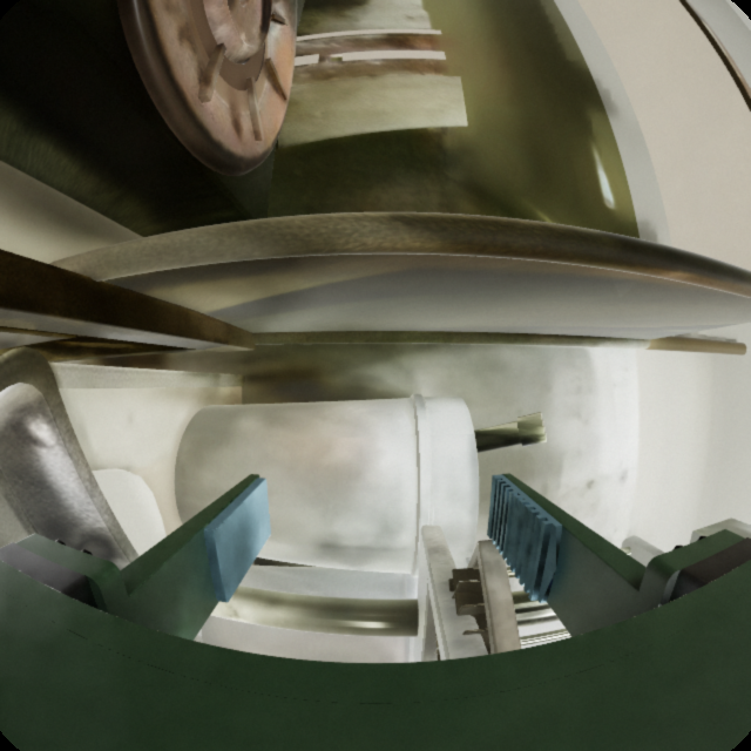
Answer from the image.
**Question:** What's the spacing between the jaw tips and the burner ring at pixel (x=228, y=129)?
**Answer:** approximately 222 millimetres

**Question:** How far across, left or right, is pixel (x=221, y=437) from the jaws?
**Answer:** left 129 millimetres

**Question:** quick one: wrist camera frame, up or down for the fingers to point at pixel (x=528, y=609)
**Answer:** down

**Question:** What move do the gripper fingers need, in their own frame, to reach pixel (x=214, y=48)?
**Answer:** left 96 millimetres, up 238 millimetres and forward 15 millimetres

**Question:** L/R offset to pixel (x=528, y=609) from the tips?
**Answer:** right 93 millimetres

